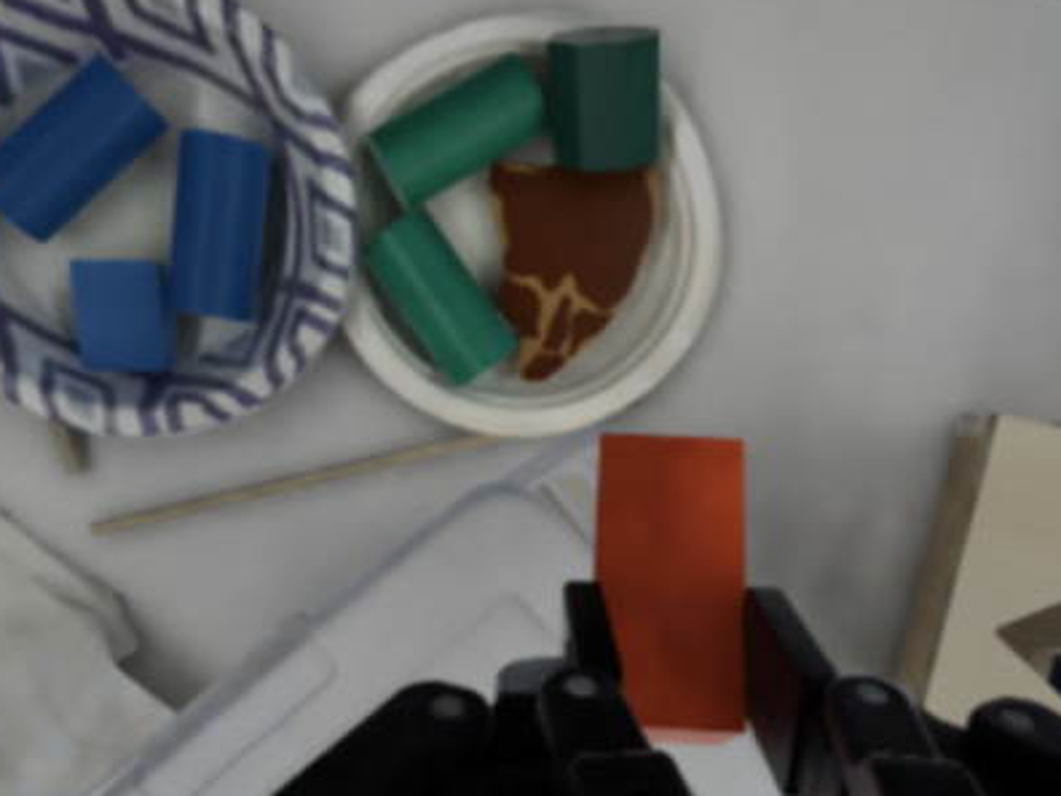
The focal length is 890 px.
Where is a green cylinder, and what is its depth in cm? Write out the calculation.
Position in the image: (446, 121)
Edges: (383, 175), (538, 86)
Size in pixels = sqrt((538 - 383)^2 + (175 - 86)^2) = 179 px
Real size ≈ 6.3 cm
Distance = focal length * real size / size in pixels = 890 * 6.3 / 179 = 31.3 cm
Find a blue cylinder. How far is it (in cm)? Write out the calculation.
Position in the image: (28, 175)
Edges: (0, 214), (135, 88)
Size in pixels = sqrt((135 - 0)^2 + (214 - 88)^2) = 185 px
Real size ≈ 6.0 cm
Distance = focal length * real size / size in pixels = 890 * 6.0 / 185 = 28.9 cm
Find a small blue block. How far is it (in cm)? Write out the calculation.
Position in the image: (129, 328)
Edges: (123, 259), (123, 371)
Size in pixels = 371 - 259 = 112 px
Real size ≈ 3.8 cm
Distance = focal length * real size / size in pixels = 890 * 3.8 / 112 = 30.2 cm
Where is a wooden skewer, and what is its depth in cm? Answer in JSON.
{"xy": [397, 456], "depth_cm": 35.1}
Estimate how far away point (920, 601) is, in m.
0.398
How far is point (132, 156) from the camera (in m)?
0.306
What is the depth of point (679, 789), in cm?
9.6
